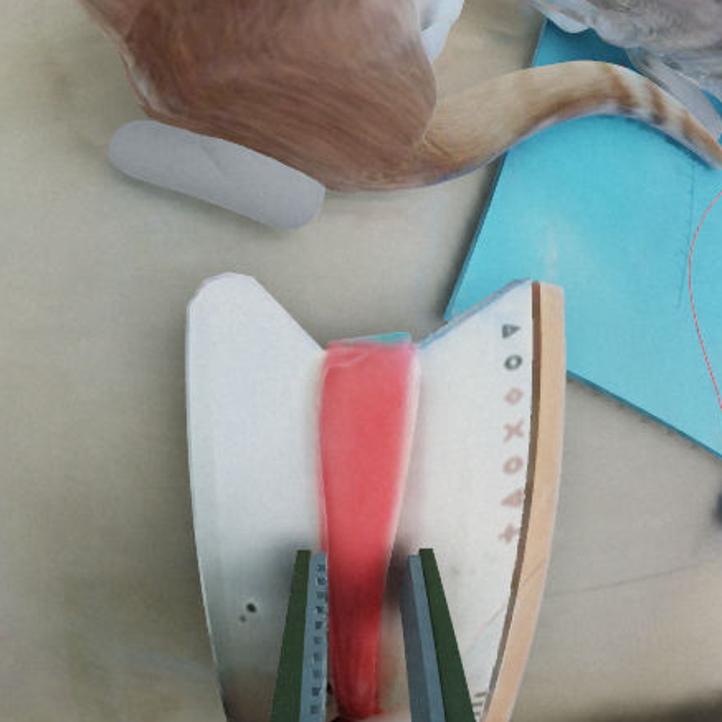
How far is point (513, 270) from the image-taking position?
0.151m

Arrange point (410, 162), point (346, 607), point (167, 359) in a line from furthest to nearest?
point (167, 359)
point (410, 162)
point (346, 607)

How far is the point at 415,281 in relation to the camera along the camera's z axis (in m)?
0.158

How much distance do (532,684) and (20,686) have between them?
311mm

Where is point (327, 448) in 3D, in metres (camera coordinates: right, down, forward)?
(-0.008, 0.022, 0.103)

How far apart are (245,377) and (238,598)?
6.5cm

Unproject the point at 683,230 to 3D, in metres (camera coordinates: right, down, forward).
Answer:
(0.163, -0.068, 0.157)

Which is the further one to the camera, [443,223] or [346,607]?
[443,223]

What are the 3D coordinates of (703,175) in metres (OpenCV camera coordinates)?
(0.194, -0.107, 0.161)

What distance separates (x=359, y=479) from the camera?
10.1 centimetres

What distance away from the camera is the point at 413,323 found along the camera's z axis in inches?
6.20

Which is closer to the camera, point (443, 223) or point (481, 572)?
point (481, 572)

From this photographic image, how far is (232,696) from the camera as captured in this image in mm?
101

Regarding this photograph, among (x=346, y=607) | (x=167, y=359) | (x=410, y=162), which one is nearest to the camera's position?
(x=346, y=607)

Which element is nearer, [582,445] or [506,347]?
[506,347]

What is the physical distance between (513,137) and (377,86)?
0.067 meters

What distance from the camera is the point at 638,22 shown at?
4.44 inches

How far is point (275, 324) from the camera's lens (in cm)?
10.5

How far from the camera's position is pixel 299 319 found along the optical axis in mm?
155

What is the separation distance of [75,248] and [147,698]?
229mm

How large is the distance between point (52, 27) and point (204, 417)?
295mm

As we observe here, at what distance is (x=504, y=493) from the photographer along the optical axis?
0.107 meters

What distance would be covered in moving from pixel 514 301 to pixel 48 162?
0.732ft
